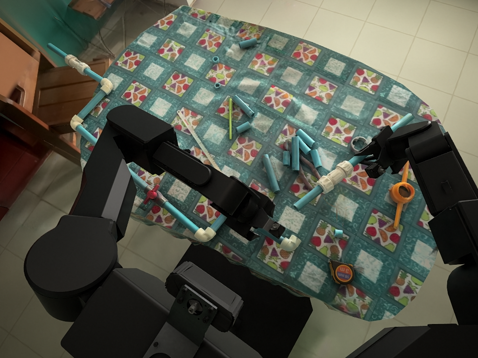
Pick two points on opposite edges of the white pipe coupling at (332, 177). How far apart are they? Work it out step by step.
Physical size ≈ 10.0 cm
Edges: (321, 187), (350, 163)
Size in the image = √((350 − 321)² + (187 − 163)²) = 38 px
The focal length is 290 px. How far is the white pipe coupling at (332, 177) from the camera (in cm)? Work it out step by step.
Depth = focal length × physical size / size in the image = 290 × 10.0 / 38 = 76.3 cm
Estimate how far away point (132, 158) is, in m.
0.68
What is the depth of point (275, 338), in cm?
120.2
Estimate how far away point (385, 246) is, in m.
0.79
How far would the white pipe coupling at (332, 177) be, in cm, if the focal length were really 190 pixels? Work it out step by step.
Depth = focal length × physical size / size in the image = 190 × 10.0 / 38 = 50.0 cm
